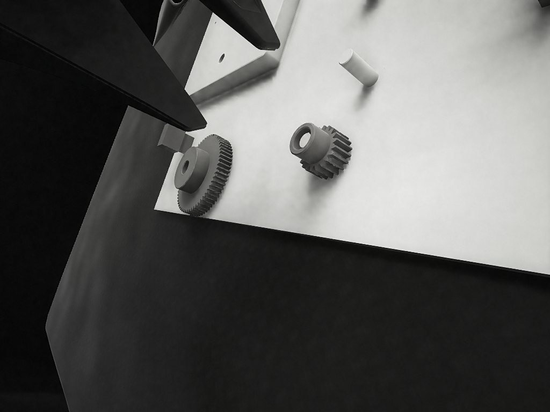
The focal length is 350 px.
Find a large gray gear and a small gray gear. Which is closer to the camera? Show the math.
Large gray gear: pixel (198, 174), depth ≈ 24.3 cm
Small gray gear: pixel (319, 153), depth ≈ 15.0 cm
Comparison: 15.0 < 24.3
Answer: small gray gear
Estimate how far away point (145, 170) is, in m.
0.438
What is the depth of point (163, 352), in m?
0.241
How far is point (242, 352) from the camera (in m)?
0.176
